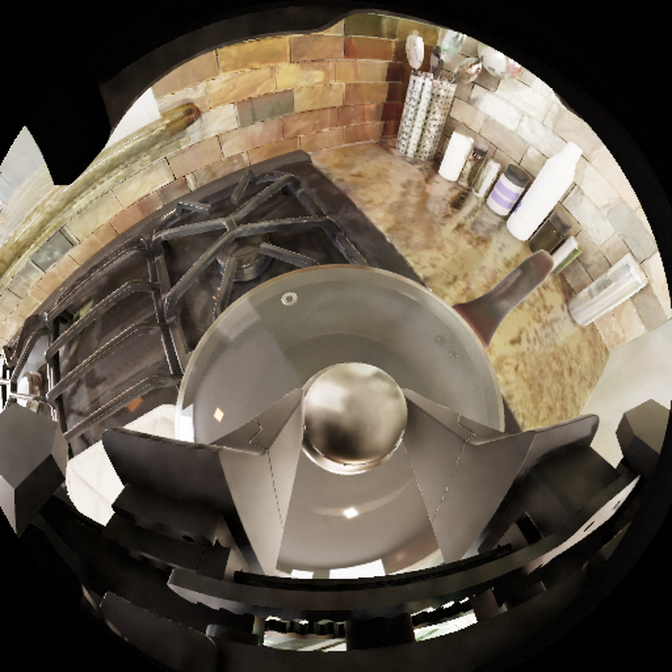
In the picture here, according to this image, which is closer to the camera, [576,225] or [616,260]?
[616,260]

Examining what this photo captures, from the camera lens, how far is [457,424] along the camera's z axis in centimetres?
6.8

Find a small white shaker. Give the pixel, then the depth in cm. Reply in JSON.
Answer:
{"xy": [456, 164], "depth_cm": 36.4}

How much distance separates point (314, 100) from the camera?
1.012 ft

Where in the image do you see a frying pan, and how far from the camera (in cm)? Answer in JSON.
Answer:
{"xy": [488, 306], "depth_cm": 17.2}

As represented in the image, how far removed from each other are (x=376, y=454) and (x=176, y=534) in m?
0.068

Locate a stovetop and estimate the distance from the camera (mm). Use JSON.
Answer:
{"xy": [173, 364], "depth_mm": 215}

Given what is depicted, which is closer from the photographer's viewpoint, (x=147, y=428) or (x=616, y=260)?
(x=147, y=428)

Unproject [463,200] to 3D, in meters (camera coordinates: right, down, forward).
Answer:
(0.227, -0.241, 0.378)

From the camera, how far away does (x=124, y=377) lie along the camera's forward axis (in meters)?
0.250

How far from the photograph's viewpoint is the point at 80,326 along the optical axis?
0.655ft

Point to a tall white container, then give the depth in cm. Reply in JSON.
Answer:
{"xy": [547, 193], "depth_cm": 25.4}

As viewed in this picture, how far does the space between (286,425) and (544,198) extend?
1.474 feet

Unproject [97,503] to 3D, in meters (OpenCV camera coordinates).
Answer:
(-0.216, 0.152, 0.127)

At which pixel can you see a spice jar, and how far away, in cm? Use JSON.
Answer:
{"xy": [504, 201], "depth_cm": 34.5}

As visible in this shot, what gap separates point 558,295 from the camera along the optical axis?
0.315 metres

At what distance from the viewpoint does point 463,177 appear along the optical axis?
378mm

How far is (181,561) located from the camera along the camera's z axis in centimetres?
2.7

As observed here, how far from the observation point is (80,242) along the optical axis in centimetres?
26.9

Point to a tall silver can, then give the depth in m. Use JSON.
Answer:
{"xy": [588, 299], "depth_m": 0.264}

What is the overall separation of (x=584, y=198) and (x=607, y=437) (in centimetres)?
51.4

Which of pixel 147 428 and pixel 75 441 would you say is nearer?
pixel 147 428

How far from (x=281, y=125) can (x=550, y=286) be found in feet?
1.715
